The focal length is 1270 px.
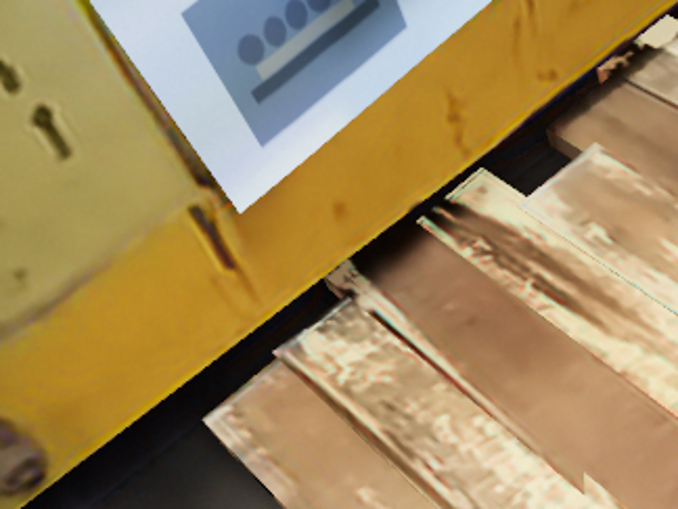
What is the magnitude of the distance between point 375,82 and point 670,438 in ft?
0.656

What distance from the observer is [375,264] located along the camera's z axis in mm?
667

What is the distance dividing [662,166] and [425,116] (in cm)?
12.8

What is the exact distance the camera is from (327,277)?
0.672 meters

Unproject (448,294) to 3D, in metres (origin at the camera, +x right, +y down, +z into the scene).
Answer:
(0.055, 0.020, 0.638)

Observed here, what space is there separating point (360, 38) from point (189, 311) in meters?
0.149

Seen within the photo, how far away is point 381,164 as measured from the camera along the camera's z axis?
24.35 inches

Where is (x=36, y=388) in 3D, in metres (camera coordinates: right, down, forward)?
(-0.130, 0.059, 0.571)

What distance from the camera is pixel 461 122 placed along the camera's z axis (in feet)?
2.079

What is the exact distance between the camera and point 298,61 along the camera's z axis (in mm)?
535

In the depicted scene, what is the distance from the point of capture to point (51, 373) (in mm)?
572

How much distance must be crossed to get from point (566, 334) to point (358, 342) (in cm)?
10.5

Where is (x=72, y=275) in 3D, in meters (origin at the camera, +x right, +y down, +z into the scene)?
(-0.110, 0.010, 0.552)

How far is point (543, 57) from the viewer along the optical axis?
643 mm

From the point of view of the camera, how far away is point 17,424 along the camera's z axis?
22.66 inches

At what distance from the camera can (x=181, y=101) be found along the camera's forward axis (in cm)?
51.7
